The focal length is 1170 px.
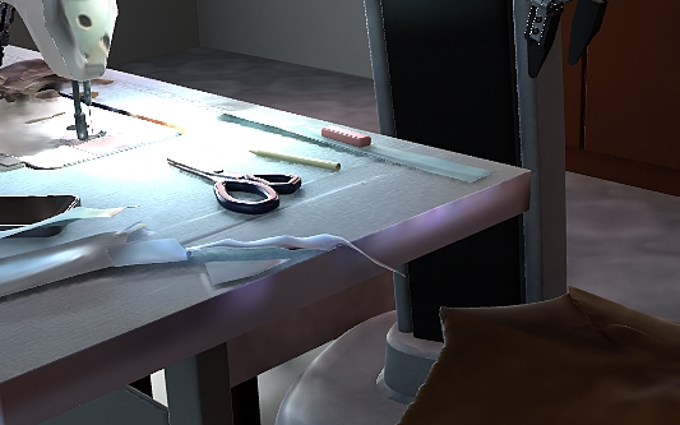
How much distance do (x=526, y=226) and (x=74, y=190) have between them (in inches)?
23.90

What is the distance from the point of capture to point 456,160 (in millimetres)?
1100

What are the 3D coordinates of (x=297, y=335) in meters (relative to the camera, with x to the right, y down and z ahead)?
(-0.067, 0.195, 1.857)

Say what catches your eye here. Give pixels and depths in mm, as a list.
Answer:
- cream pencil (314,161): 1093 mm
- pale cloth (36,273): 862 mm
- pale strip (422,164): 1084 mm

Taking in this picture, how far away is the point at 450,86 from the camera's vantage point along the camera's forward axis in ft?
4.54

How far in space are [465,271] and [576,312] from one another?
1.178 ft

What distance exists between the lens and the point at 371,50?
1.42 m

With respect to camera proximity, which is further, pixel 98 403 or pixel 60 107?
pixel 60 107

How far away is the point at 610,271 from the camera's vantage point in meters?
2.62

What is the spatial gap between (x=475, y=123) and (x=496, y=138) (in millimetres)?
31

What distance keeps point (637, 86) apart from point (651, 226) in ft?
1.30

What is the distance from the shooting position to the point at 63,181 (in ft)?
3.58

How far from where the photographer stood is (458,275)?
150.6cm

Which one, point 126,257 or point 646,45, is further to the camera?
point 646,45

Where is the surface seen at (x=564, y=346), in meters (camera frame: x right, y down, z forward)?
(0.205, 0.122, 1.070)

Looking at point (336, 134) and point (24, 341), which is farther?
point (336, 134)

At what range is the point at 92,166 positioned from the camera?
3.713 feet

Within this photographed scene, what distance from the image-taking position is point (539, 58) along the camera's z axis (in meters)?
0.94
